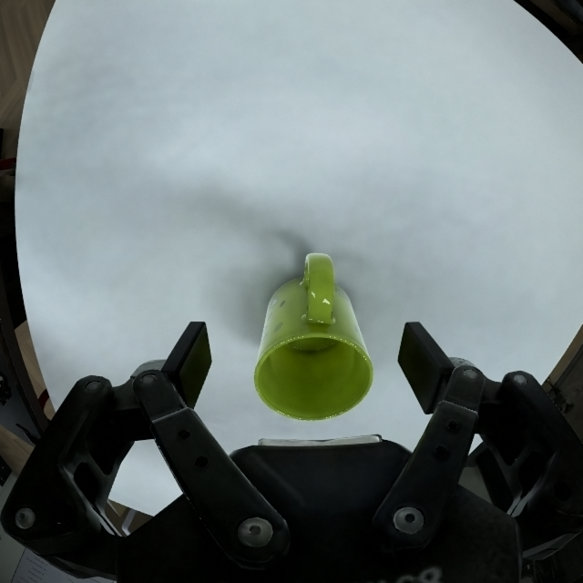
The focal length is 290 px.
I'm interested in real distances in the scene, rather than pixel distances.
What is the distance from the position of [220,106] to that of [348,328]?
0.20 metres

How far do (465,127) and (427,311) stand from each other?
18.6 cm

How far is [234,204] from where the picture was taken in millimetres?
239

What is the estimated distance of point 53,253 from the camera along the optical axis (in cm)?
25.9

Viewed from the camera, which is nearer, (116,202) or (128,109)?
(128,109)

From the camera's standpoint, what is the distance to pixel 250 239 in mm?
253

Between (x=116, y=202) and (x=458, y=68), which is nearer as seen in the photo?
(x=458, y=68)

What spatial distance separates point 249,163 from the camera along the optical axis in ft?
0.73

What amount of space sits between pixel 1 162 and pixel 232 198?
0.39 m

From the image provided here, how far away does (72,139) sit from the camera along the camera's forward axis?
8.10 inches

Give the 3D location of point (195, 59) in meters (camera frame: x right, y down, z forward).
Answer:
(-0.081, -0.195, 0.182)

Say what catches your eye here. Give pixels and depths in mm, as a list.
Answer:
- green cup (335, 360): 265 mm

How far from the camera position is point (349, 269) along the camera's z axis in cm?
26.3

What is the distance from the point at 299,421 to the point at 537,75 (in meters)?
0.50

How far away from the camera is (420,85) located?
18.7 centimetres

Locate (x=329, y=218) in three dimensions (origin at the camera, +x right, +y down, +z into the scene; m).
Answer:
(0.032, -0.063, 0.243)

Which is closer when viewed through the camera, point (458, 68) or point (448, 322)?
point (458, 68)

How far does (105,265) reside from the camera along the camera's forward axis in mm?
266
